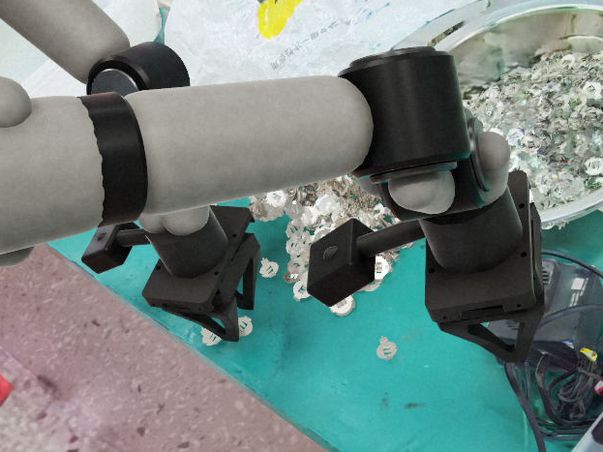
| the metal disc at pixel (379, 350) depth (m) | 1.3 |
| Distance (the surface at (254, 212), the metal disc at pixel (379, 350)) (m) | 0.2 |
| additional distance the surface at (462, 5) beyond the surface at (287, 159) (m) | 0.6 |
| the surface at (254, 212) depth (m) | 1.4 |
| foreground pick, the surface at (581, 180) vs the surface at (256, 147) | surface at (256, 147) |
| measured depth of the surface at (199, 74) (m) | 1.5 |
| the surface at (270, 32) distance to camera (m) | 1.5 |
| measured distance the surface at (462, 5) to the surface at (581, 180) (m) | 0.2 |
